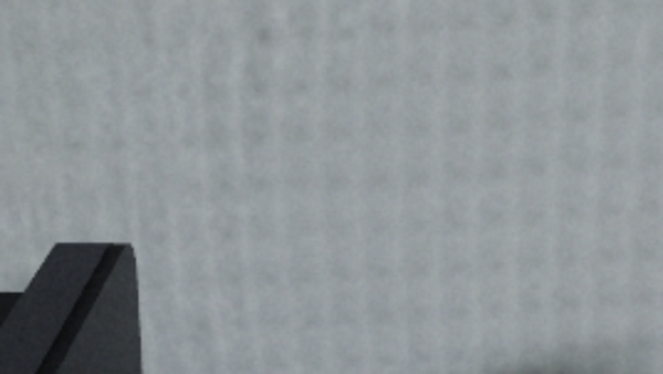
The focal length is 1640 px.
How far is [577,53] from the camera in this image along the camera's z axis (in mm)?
316

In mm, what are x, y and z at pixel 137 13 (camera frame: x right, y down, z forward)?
(-37, -33, 317)

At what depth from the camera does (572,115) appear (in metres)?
0.32

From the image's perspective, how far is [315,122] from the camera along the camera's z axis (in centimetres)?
32.7

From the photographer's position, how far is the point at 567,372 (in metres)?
0.36

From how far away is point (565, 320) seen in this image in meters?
0.35

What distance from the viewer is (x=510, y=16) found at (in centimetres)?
31.3

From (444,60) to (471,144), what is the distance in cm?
2.0

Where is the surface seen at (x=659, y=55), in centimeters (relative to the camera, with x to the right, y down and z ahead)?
(6.4, -2.5, 31.6)

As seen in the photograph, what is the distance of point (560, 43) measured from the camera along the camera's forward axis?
31.5cm

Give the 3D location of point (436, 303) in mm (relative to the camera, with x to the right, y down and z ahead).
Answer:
(22, 25, 349)

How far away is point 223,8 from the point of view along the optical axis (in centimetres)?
31.5

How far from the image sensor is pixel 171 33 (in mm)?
319
